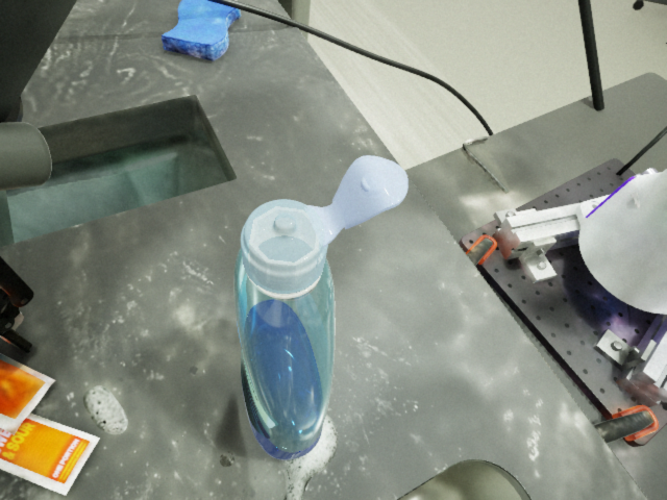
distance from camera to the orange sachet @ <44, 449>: 29.7 cm.
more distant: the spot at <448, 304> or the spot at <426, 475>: The spot at <448, 304>.
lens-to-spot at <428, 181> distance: 64.4 cm.
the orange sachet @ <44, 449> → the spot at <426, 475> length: 27.6 cm.
